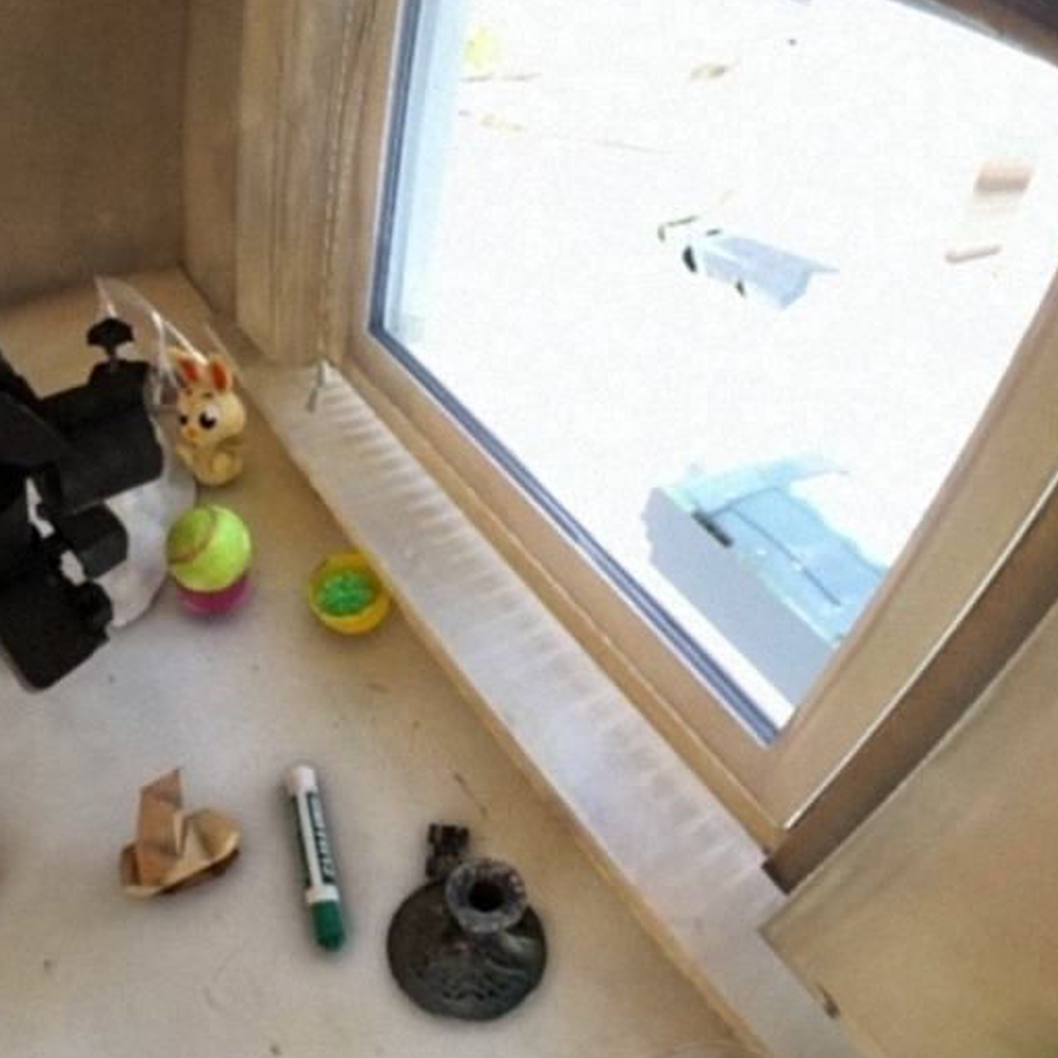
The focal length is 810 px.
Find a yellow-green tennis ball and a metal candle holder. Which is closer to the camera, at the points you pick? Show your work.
Yellow-green tennis ball: at (210, 554), depth ~ 53.1 cm
Metal candle holder: at (482, 926), depth ~ 36.1 cm
Comparison: 36.1 < 53.1
Answer: metal candle holder
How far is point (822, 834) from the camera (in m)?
0.38
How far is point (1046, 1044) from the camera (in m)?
0.25
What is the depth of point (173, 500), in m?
0.66
